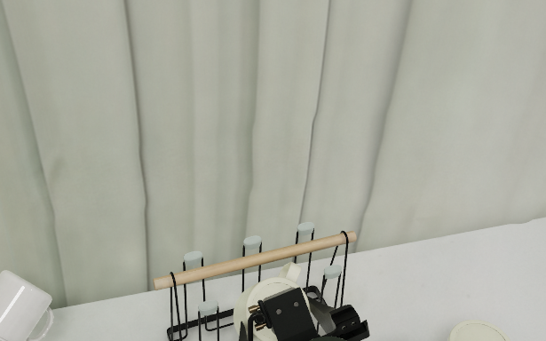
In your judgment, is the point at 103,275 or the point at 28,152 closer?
the point at 28,152

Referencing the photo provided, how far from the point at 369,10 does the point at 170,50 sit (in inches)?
9.51

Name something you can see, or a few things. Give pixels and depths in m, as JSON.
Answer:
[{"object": "white mug", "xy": [19, 307], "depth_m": 0.806}, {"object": "black wire cup rack", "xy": [244, 264], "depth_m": 0.848}]

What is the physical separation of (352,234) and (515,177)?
37.0cm

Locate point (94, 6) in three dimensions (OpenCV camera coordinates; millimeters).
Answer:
(-188, -173, 743)

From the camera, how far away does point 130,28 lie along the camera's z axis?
0.77 metres

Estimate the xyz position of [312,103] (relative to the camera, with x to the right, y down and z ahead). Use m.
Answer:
(0.051, -0.087, 0.904)

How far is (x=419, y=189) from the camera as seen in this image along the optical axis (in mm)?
1076

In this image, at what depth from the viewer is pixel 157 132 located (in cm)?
87.2

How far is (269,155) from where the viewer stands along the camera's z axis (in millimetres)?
943

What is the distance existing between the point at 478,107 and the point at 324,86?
25.2 centimetres

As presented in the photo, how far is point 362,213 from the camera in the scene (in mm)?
1072

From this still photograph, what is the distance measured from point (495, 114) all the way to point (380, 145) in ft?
0.59

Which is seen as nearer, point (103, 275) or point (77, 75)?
point (77, 75)

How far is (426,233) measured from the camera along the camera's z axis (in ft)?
3.77

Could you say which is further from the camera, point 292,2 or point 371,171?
point 371,171

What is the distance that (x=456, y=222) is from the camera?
1150 mm

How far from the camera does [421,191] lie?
1.08 m
